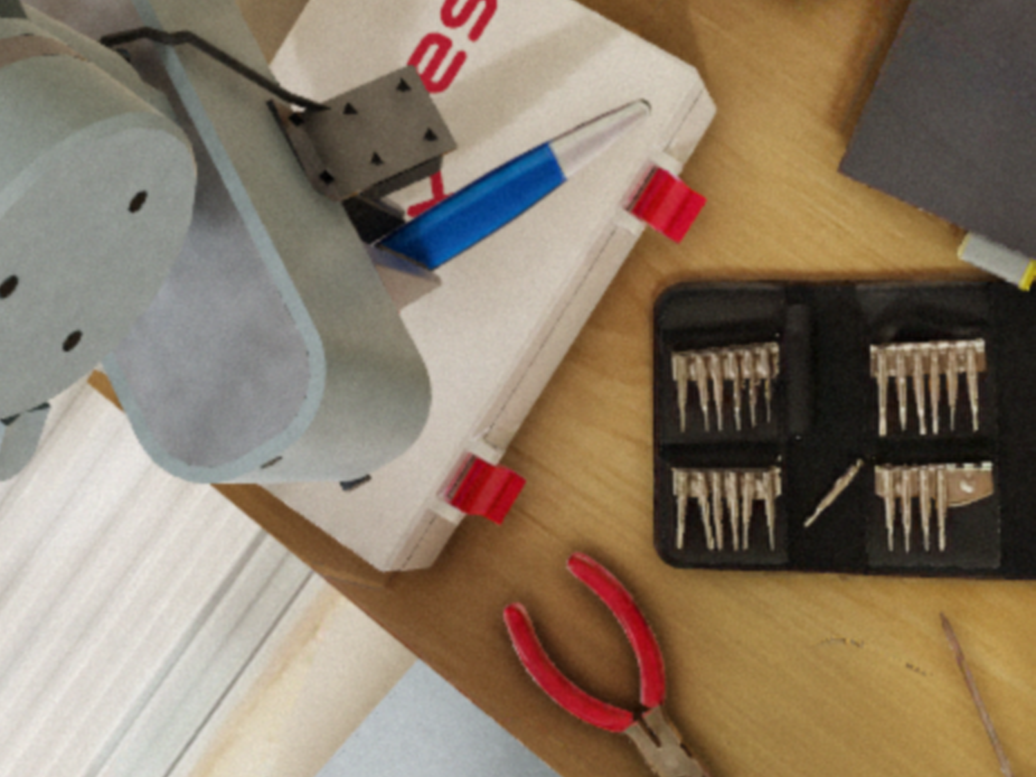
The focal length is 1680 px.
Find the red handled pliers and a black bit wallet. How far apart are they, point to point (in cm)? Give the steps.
Red handled pliers: at (676, 762), depth ≈ 60.7 cm
Black bit wallet: at (938, 366), depth ≈ 60.1 cm
Gap across the image ≈ 17.1 cm
Depth gap = 60.7 − 60.1 = 0.6 cm
Distance = √(gap across the image² + depth gap²) = √(17.1² + 0.6²) = 17.1 cm
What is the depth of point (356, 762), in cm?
110.4
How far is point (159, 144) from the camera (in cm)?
23.0
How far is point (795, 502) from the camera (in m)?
0.611
